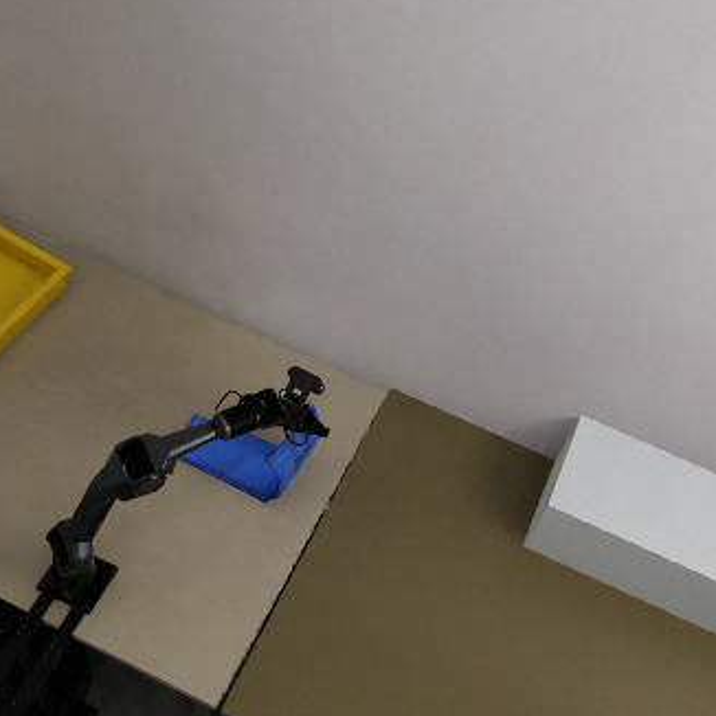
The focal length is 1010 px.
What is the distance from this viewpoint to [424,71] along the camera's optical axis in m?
1.75

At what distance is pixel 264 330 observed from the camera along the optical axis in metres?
2.57

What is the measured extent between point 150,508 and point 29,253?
28.88 inches

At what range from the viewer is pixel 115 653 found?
2.07 m

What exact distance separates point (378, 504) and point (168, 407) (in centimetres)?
54.8

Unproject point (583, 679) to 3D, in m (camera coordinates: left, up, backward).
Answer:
(-0.485, -0.693, -2.151)

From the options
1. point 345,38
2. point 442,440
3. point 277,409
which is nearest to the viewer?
point 345,38

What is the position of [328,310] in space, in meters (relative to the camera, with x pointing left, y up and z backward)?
(0.068, 0.110, -2.390)

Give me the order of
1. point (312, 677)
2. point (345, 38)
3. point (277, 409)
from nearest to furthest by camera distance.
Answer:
point (345, 38) → point (277, 409) → point (312, 677)

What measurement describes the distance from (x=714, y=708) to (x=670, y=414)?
0.65 m

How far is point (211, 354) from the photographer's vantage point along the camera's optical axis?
98.69 inches

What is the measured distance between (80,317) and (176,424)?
0.39 m

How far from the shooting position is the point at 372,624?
2167 mm

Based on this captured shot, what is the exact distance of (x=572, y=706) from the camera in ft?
6.94

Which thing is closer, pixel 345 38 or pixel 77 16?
pixel 345 38

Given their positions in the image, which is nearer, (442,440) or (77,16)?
(77,16)

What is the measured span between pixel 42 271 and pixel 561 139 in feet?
4.62

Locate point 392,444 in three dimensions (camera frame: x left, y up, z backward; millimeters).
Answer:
(-83, -209, -2423)

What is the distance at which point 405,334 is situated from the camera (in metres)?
2.33

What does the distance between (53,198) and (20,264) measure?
7.69 inches

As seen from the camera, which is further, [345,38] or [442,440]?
[442,440]

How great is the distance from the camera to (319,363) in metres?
2.53

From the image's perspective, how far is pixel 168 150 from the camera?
2.20 m
